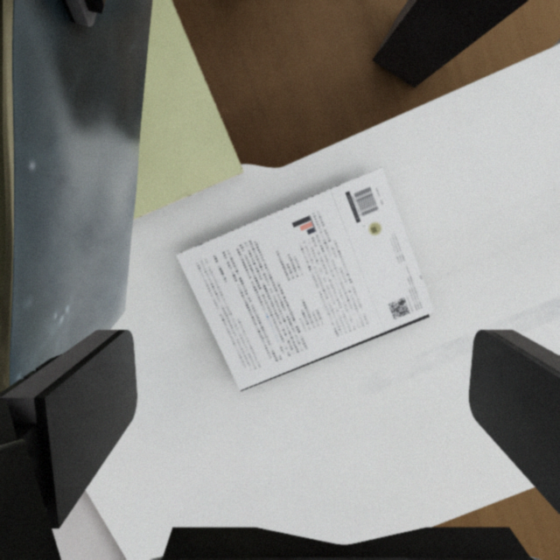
Of the white book at <353, 290> and pixel <221, 420>, which is a longer way from the camera?
Answer:
Pixel <221, 420>
Of pixel <21, 551> and pixel <170, 97>, which is a longer way from the camera?
Answer:
Pixel <170, 97>
Of pixel <449, 26> and pixel <497, 271>, which is a longer way from the camera?
Answer:
Pixel <449, 26>
distance camera pixel <482, 501>
In cm, please.
Answer:
62.0cm
Compute the norm of the vector from pixel <221, 420> to the white book at <353, 290>. In cm, please.
Answer:
26.2cm
I'd like to know the distance between pixel <21, 551> and pixel <449, 26>. In cm, please.
Answer:
101.5cm
Work out how far pixel <482, 501> is from pixel <170, 97>. In cm, please.
Answer:
69.7cm
How much distance lies between pixel <388, 411> and pixel <497, 271>, point to point? In cm, please.
Answer:
23.8cm
